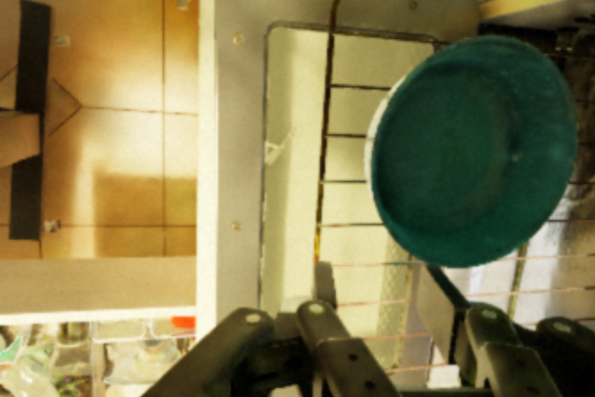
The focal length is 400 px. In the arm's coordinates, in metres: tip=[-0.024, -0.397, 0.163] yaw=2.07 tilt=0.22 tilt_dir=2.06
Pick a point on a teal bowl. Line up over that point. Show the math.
Teal bowl: pixel (463, 156)
Where the gripper would land: (297, 197)
Gap right in the image ≈ 0.082 m
Gap up in the image ≈ 0.045 m
Image right, in the arm's axes = (cos(yaw), sin(yaw)) = (cos(2.07), sin(2.07)) = (-0.479, 0.878)
Image up, in the arm's axes = (-sin(yaw), cos(yaw)) = (-0.878, -0.479)
Move = gap right * image right + gap up * image up = 0.082 * (-0.479, 0.878) + 0.045 * (-0.878, -0.479) = (-0.079, 0.050) m
Goal = tip + move = (-0.024, -0.397) + (-0.079, 0.050) = (-0.103, -0.347) m
Length of the move = sqrt((-0.079)^2 + 0.050^2) = 0.093 m
Lined up already (within 0.02 m)? 0.093 >= 0.02, so no
